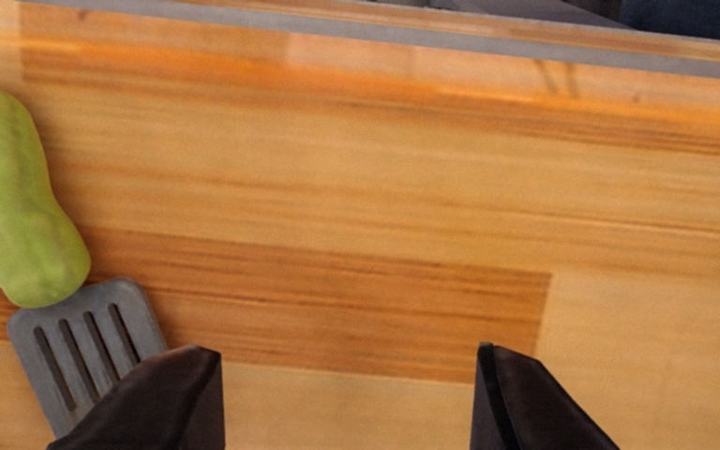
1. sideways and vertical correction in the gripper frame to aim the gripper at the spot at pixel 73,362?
In the tool frame, pointing the fingers straight at the spot at pixel 73,362 calls for a shift of 6.3 centimetres to the left and 1.8 centimetres down.
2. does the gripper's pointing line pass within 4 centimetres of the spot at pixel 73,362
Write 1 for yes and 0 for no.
0
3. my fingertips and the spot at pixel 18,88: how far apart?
The fingertips are 9.3 centimetres from the spot at pixel 18,88.
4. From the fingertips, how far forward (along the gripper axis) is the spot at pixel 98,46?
I'd say 4.6 centimetres.
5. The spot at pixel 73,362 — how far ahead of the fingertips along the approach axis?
Close to 4.0 centimetres.
